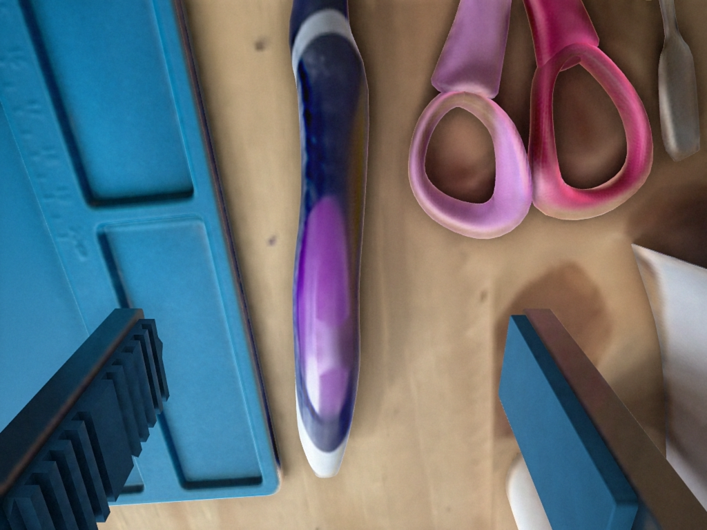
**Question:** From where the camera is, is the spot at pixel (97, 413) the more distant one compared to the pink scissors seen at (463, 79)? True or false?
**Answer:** false

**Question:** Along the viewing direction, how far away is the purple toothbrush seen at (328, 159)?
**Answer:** Roughly 0.106 meters.

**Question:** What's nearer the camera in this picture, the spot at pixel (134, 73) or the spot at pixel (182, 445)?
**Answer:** The spot at pixel (134, 73) is nearer.

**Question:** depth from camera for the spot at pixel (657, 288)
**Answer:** The camera is 0.128 meters from the spot at pixel (657, 288).

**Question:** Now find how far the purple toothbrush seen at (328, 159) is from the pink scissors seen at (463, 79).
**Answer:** I'd say 0.033 meters.

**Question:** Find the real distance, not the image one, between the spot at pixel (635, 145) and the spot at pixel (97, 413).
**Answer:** 0.119 meters

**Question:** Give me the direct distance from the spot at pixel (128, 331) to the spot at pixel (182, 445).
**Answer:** It comes to 0.071 meters.

